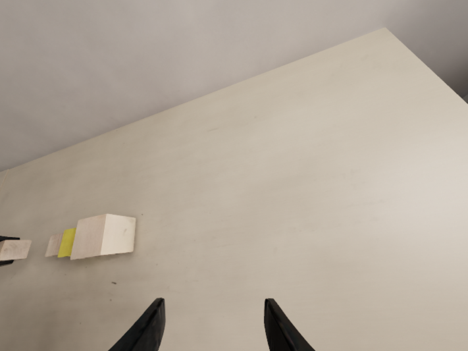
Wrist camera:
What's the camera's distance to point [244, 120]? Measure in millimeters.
398
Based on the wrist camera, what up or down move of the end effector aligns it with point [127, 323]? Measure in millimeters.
down by 217
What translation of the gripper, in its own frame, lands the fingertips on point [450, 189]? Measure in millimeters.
right by 371, up by 65, forward by 142
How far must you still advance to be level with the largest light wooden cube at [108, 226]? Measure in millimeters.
208
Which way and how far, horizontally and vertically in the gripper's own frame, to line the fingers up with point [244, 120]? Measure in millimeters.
right by 68, up by 223
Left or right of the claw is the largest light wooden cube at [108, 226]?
left
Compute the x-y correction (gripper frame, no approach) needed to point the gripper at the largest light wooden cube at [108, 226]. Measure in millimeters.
left by 228, down by 23
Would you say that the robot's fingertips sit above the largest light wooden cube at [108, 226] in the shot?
no
